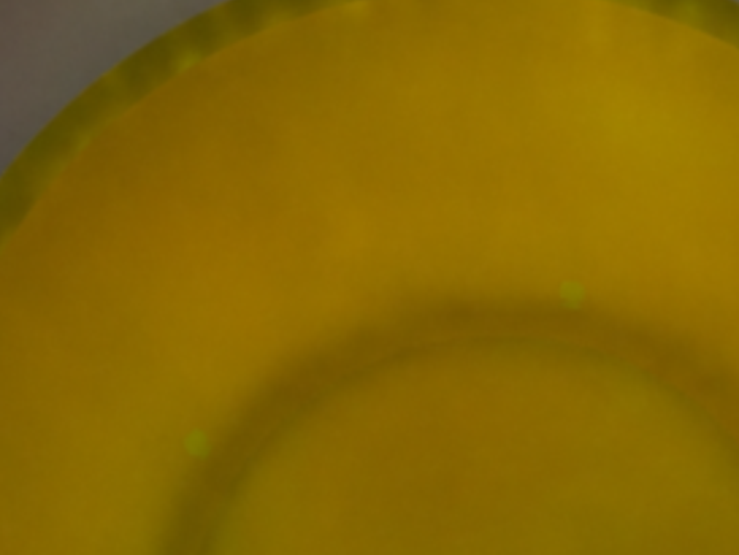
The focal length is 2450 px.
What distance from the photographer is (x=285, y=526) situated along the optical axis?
156mm

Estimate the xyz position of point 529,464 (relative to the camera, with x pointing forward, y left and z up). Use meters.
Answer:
(0.156, -0.010, -0.012)

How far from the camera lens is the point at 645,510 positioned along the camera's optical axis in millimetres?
154

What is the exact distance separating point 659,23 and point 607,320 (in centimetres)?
2.8

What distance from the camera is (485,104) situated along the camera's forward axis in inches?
5.80

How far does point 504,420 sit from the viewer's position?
6.19 inches

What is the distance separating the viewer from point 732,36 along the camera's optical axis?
13.1 cm

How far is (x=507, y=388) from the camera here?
0.158 m

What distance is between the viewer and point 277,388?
0.159 m

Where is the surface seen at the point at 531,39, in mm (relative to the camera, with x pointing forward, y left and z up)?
(141, -9, 14)

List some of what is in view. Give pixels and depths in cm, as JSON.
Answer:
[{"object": "yellow cup", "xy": [404, 217], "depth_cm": 15.5}]

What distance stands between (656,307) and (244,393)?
2.7 centimetres

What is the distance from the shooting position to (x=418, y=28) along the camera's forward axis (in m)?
0.141
